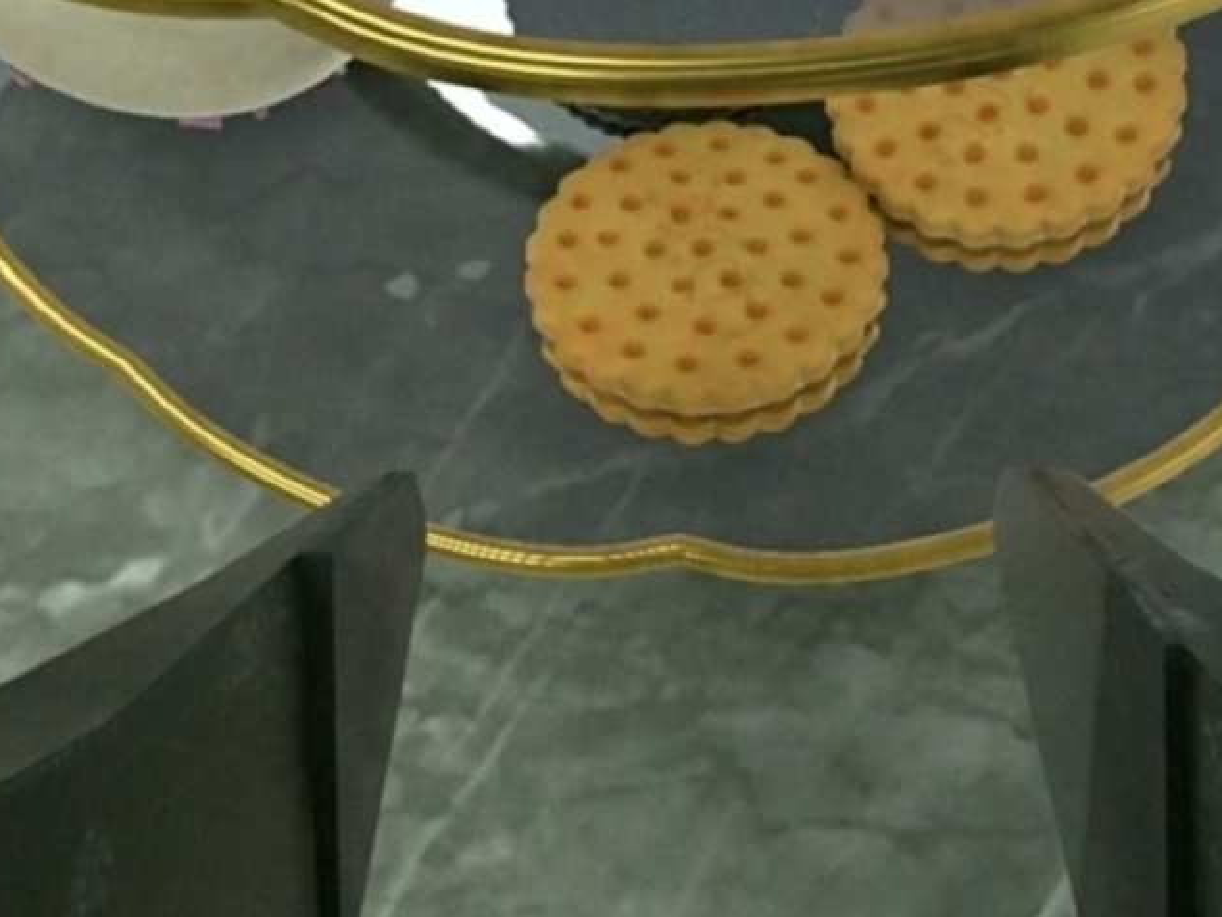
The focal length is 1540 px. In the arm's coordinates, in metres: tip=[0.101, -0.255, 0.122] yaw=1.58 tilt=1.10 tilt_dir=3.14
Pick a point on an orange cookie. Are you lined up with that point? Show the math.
Orange cookie: pixel (683, 275)
Where the gripper would land if lowered vertically: (717, 506)
Gap right in the image ≈ -0.004 m
Gap up in the image ≈ 0.030 m
Image right, in the arm's axes = (cos(yaw), sin(yaw)) = (cos(1.58), sin(1.58)) = (-0.009, 1.000)
Image up, in the arm's axes = (-sin(yaw), cos(yaw)) = (-1.000, -0.009)
Move = gap right × image right + gap up × image up = -0.004 × (-0.009, 1.000) + 0.030 × (-1.000, -0.009) = (-0.030, -0.004) m
New position = tip + move = (0.101, -0.255) + (-0.030, -0.004) = (0.071, -0.259) m
Length of the move = √((-0.030)² + (-0.004)²) = 0.030 m
Lined up (within 0.02 m)? 0.030 ≥ 0.02, so no
